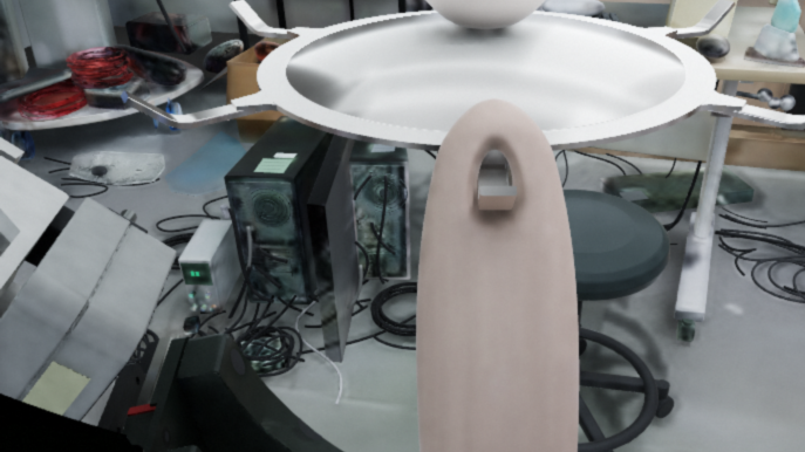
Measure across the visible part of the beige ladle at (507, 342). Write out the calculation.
Physical size ≈ 2.3 cm
Endpoints: (416, 342), (578, 342)
Size in pixels = 578 - 416 = 162 px
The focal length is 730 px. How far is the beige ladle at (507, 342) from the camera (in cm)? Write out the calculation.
Distance = focal length · physical size / size in pixels = 730 · 2.3 / 162 = 10.4 cm
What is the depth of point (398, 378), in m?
1.602
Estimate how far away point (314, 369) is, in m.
1.631
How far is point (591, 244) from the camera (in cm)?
120.9
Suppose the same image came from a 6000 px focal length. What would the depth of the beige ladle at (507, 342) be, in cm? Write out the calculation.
Distance = focal length · physical size / size in pixels = 6000 · 2.3 / 162 = 85.2 cm
